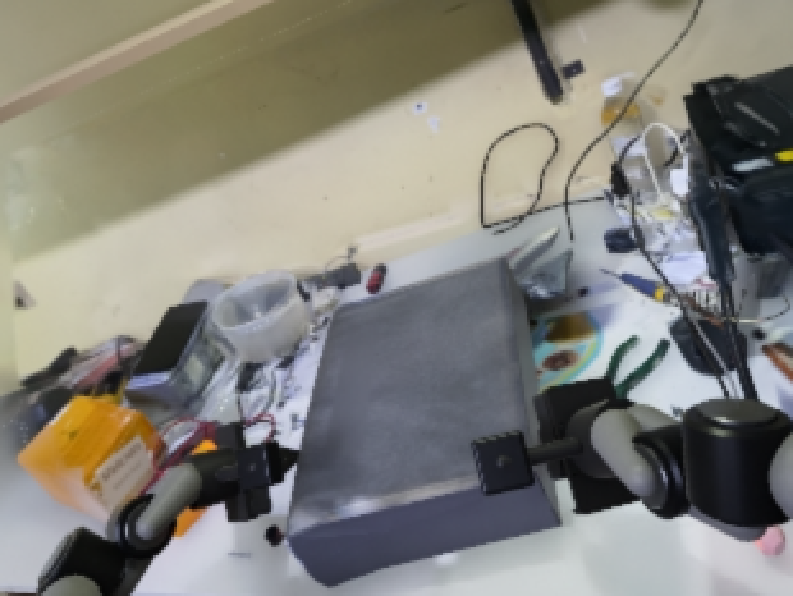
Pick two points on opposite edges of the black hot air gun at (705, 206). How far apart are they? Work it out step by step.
Physical size ≈ 18.1 cm
Edges: (686, 145), (731, 286)
Apparent size = √((731 − 686)² + (286 − 145)²) = 148 px
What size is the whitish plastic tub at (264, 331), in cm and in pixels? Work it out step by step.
Physical size ≈ 13.5 cm
Edges: (235, 346), (296, 285)
Apparent size = √((296 − 235)² + (346 − 285)²) = 86 px
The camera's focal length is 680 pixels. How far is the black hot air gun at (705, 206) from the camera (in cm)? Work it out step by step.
Depth = focal length × physical size / apparent size = 680 × 18.1 / 148 = 83.2 cm
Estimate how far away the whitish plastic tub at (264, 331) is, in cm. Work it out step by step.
Depth = focal length × physical size / apparent size = 680 × 13.5 / 86 = 106.7 cm
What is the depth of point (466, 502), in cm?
64.3
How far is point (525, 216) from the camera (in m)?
1.14
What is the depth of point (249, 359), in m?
1.12
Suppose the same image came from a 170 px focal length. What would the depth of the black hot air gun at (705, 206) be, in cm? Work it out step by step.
Depth = focal length × physical size / apparent size = 170 × 18.1 / 148 = 20.8 cm
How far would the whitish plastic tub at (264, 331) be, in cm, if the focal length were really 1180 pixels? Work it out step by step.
Depth = focal length × physical size / apparent size = 1180 × 13.5 / 86 = 185.2 cm
